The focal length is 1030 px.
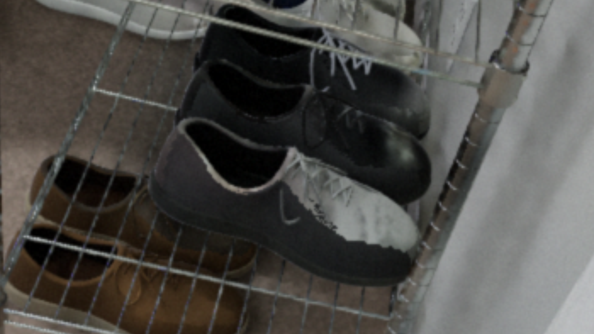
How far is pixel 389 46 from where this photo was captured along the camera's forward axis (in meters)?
1.330

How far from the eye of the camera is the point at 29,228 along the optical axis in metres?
1.118

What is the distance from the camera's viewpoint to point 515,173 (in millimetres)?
879

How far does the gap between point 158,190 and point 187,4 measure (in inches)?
19.70

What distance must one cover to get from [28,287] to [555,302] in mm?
676

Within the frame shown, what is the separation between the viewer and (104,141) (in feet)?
4.596

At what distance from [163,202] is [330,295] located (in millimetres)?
277

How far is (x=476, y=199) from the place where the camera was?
1007 millimetres

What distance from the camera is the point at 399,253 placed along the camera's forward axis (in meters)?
1.089

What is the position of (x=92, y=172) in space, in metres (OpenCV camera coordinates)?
(-0.251, 0.006, 1.286)

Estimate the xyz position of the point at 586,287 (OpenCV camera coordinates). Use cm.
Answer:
(17.1, 7.1, 59.8)

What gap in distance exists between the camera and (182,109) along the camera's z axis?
1.194 metres

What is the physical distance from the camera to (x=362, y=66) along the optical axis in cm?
123.9
